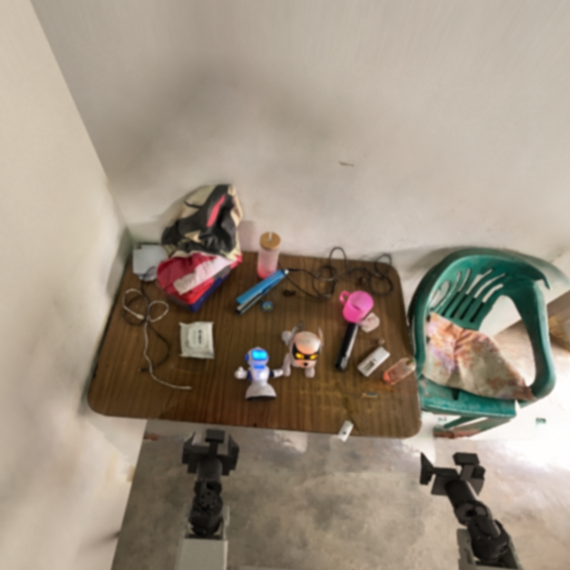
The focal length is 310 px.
Question: From the camera, how far is the green plastic chair at [456, 310]? Report lengths in cm. Roughly is fine. Don't use digits.
Answer: One hundred forty-three centimetres.

Question: Say whether the white papers at [146, 263] sits closer to the lens than the spot at pixel [222, 461] does.
Answer: No.

Question: is the floral cloth at [483, 371] more distant from the lens than the spot at pixel [243, 341]
Answer: Yes.

Question: How far into the scene is the spot at pixel [386, 354], counting from the camera? Report lengths in cm. Roughly is fine. Don't use digits.
Answer: One hundred nine centimetres.

Question: If you stretched a string from the floral cloth at [483, 371] straight to the green plastic chair at [456, 310], how long would it be? Report lengths in cm. Roughly is fine. Don't use digits.
Answer: Twenty-eight centimetres.

Question: the depth at the spot at pixel [382, 295]? Report lengths in cm. Roughly is fine. Don't use digits.
Answer: One hundred twenty-five centimetres.

